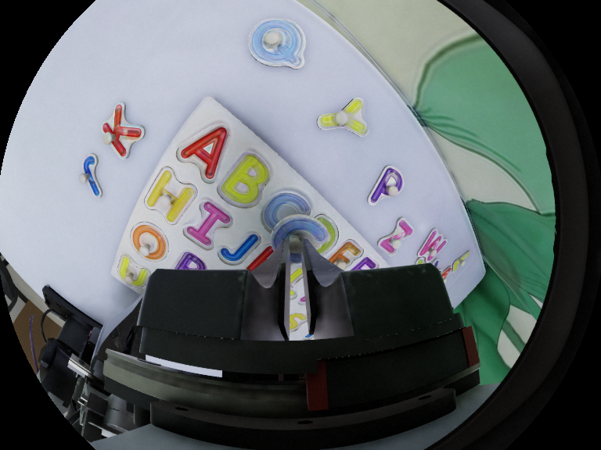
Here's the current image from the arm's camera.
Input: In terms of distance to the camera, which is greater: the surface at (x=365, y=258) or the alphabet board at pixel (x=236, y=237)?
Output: surface at (x=365, y=258)
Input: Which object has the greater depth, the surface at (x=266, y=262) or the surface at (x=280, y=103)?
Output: surface at (x=280, y=103)
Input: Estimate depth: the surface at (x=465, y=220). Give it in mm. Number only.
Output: 244
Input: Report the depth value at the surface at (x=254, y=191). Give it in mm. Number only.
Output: 170
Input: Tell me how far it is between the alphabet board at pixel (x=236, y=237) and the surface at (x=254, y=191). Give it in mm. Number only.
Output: 46
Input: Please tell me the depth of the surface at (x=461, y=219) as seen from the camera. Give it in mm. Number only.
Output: 241
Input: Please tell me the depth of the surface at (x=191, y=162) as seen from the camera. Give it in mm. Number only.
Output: 147
